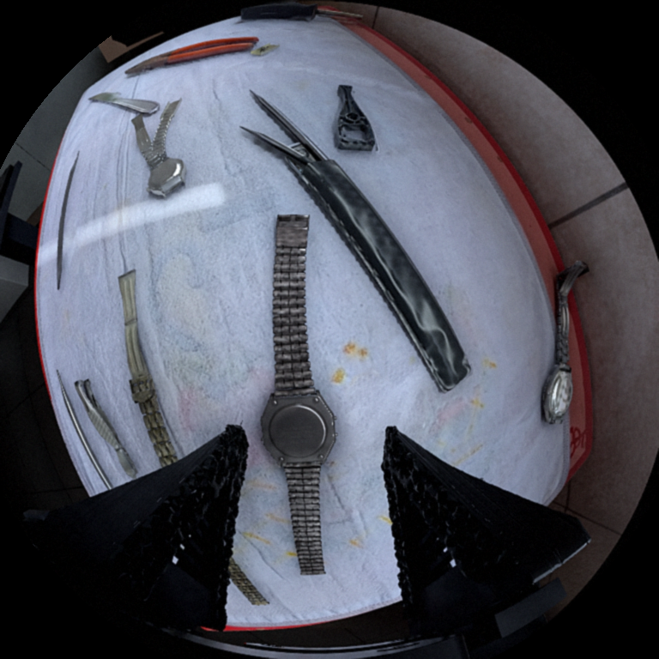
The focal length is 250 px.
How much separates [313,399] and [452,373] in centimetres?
7.1

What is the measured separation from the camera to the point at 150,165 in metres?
0.115

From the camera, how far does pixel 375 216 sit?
117 millimetres

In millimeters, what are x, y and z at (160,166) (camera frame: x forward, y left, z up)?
(110, 106, 103)

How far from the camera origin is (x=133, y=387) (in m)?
0.107

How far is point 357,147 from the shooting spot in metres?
0.126

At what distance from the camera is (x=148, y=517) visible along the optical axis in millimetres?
29

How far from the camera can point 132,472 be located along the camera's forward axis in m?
0.101

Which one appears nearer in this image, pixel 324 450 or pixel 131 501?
pixel 131 501

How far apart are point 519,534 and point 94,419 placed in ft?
0.617

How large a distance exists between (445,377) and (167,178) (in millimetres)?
194

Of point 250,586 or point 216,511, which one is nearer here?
point 216,511

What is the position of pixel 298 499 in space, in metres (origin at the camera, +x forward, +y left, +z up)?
(0.110, 0.016, -0.089)

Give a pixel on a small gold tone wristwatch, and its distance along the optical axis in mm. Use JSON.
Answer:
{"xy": [143, 396], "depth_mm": 104}

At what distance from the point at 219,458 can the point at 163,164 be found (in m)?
0.166

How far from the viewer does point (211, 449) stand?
6.4 cm

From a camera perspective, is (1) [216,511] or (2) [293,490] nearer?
(1) [216,511]

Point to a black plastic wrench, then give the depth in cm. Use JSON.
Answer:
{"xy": [359, 116], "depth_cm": 12.6}

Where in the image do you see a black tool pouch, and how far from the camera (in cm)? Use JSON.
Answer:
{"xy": [408, 287], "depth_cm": 11.6}

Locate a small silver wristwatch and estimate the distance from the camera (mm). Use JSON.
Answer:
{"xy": [162, 176], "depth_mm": 110}

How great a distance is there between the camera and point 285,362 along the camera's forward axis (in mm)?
115
